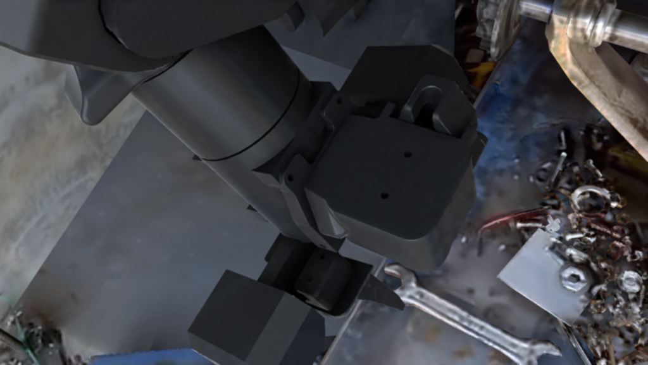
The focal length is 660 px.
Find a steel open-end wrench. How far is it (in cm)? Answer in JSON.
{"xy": [502, 339], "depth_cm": 37.1}
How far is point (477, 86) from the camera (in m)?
0.691
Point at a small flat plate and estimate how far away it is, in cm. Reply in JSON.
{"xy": [546, 262], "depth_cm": 37.9}
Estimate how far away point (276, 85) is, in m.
0.256
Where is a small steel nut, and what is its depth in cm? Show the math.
Location: (578, 275)
Endpoints: (561, 287), (583, 271)
Apparent size = √((583 − 561)² + (287 − 271)²) = 27 px
True size ≈ 1.5 cm
Distance from the camera = focal length × true size / apparent size = 660 × 1.5 / 27 = 36.7 cm
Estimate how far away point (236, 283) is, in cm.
30.3
